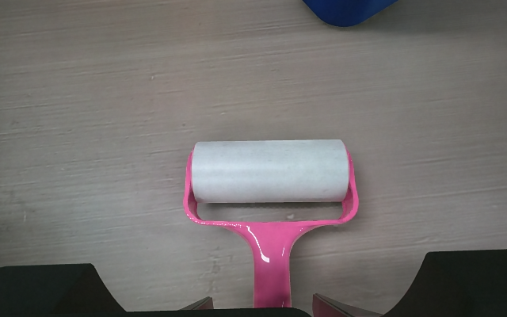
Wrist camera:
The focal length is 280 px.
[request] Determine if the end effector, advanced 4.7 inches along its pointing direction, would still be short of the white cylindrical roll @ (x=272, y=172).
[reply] No
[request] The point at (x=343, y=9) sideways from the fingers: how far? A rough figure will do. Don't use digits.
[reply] Right by three inches
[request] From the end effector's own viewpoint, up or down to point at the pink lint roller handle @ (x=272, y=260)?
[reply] Up
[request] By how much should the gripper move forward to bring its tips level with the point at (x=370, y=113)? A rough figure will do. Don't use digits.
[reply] Five inches
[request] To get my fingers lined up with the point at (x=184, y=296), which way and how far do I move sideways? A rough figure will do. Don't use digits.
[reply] Left by two inches
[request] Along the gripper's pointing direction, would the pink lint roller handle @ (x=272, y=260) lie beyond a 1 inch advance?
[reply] No
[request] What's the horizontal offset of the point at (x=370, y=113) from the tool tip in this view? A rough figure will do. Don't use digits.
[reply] Right by four inches
